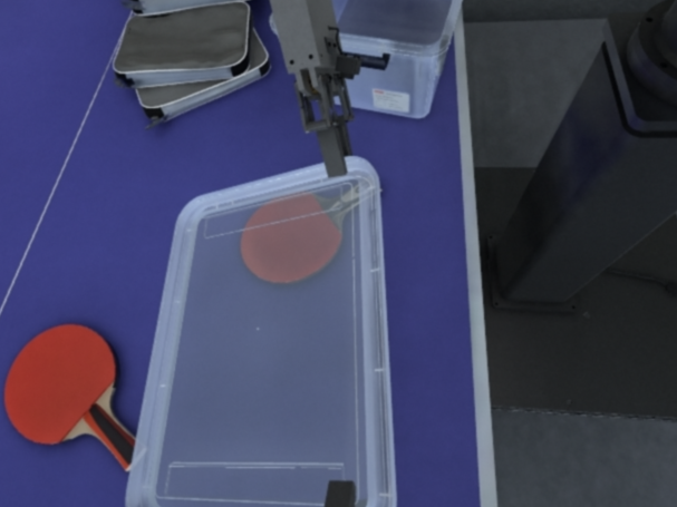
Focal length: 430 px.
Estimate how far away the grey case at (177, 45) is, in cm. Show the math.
Physical size ≈ 27.2 cm
Edges: (117, 52), (251, 38)
Apparent size = √((251 - 117)² + (52 - 38)²) = 135 px
Depth = focal length × physical size / apparent size = 430 × 27.2 / 135 = 86.6 cm
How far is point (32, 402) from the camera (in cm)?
60.5
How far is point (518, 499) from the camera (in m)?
1.127
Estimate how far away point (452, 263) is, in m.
0.658
